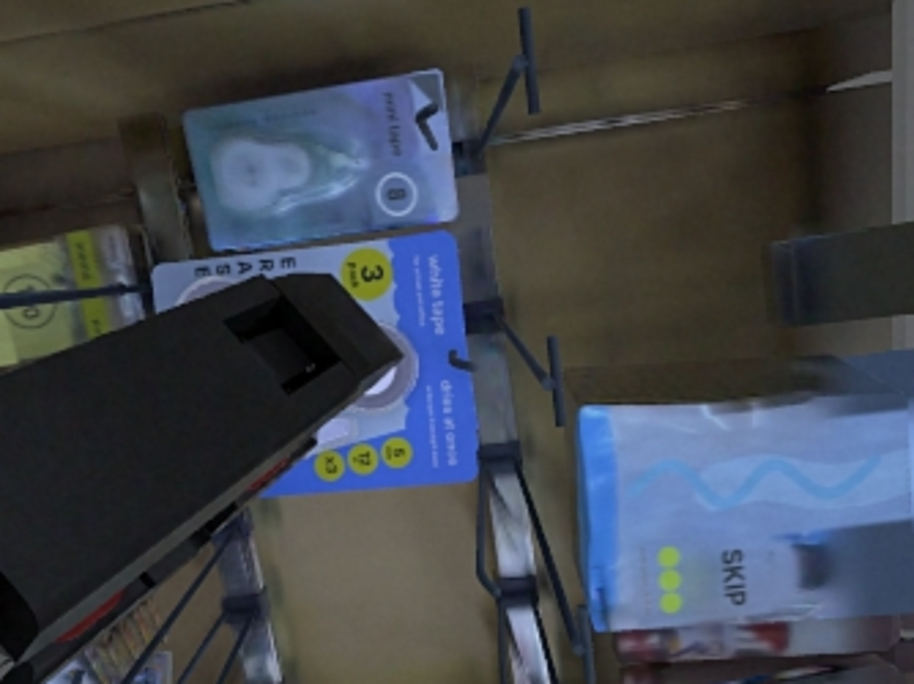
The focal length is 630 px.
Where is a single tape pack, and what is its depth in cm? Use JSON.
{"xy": [302, 146], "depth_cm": 35.8}
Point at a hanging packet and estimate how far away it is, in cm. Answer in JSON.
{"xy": [721, 491], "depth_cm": 30.4}
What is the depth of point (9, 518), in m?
0.095
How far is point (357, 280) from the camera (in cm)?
32.3
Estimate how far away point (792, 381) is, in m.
0.306
